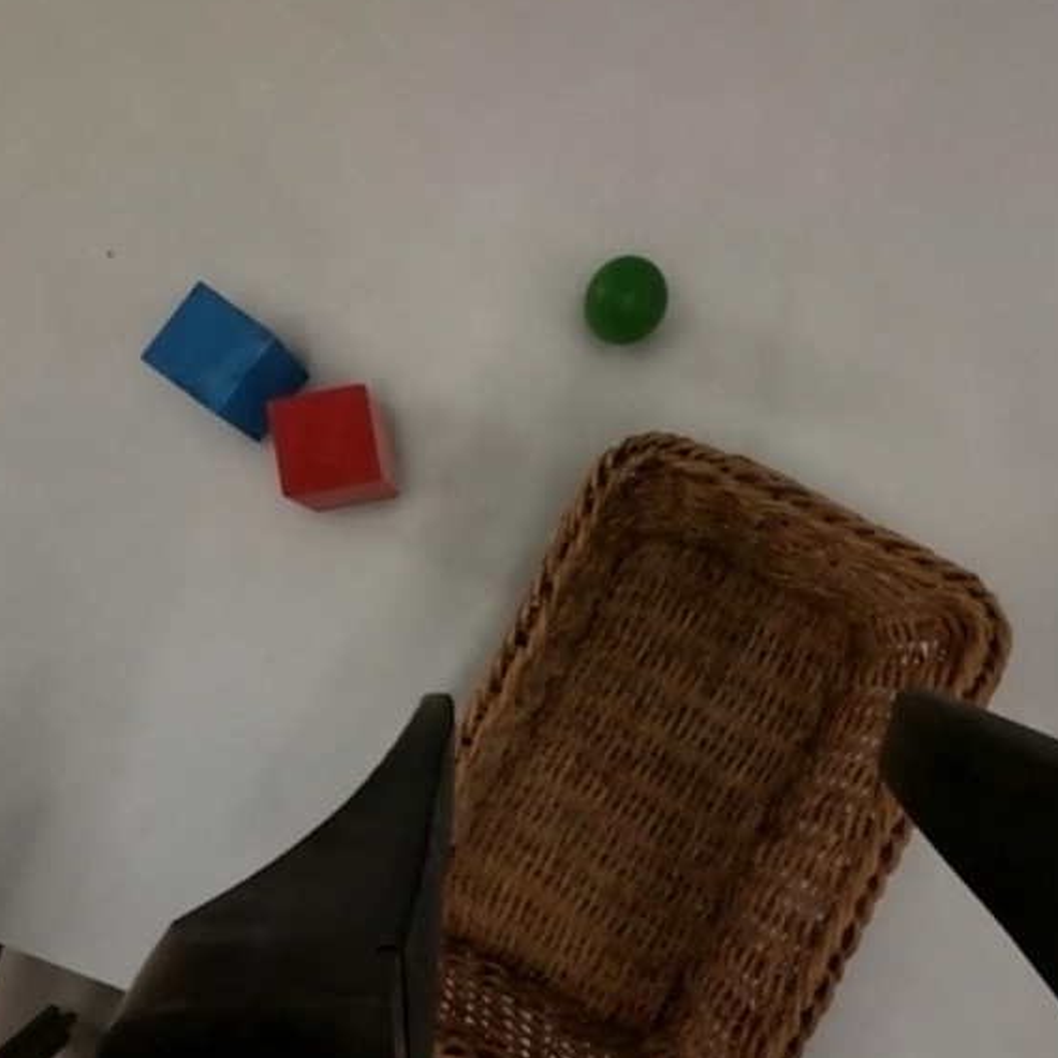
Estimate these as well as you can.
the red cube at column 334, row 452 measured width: 6 cm
